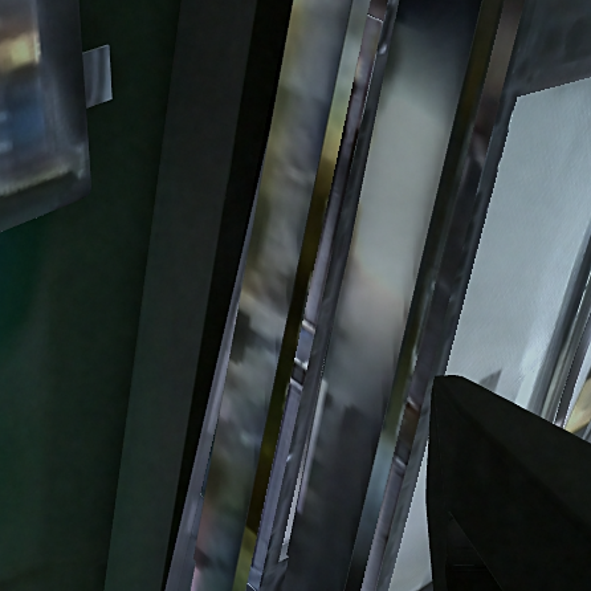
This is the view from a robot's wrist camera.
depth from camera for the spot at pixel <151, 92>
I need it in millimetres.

Looks like 261 mm.

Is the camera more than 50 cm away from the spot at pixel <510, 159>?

nope

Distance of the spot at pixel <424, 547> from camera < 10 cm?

nope

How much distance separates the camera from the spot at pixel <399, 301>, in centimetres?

It's about 22.5 cm away.

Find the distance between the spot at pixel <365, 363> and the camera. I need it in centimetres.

That's 23.6 cm.

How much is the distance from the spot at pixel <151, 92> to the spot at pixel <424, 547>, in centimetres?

Close to 12.0 cm.

